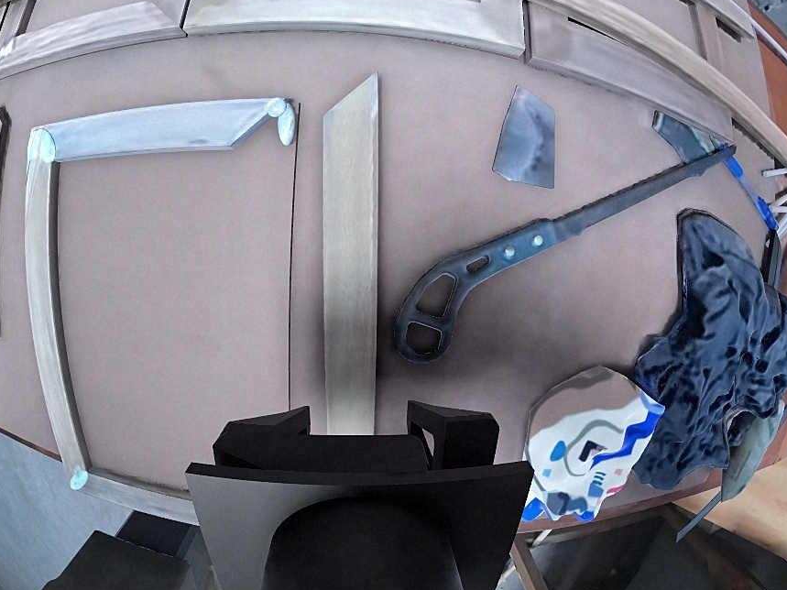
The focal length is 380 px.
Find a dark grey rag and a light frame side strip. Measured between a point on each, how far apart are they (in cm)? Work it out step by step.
Dark grey rag: pixel (715, 357), depth ≈ 18.2 cm
Light frame side strip: pixel (341, 124), depth ≈ 19.3 cm
Gap in the image plane ≈ 30.4 cm
Depth gap = 19.3 - 18.2 = 1.1 cm
Straight-line distance = sqrt(gap in the image plane^2 + depth gap^2) = sqrt(30.4^2 + 1.1^2) = 30.4 cm
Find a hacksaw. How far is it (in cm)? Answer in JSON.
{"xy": [504, 250], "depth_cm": 20.7}
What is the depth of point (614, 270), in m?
0.22
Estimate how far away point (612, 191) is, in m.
0.21
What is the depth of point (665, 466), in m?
0.21
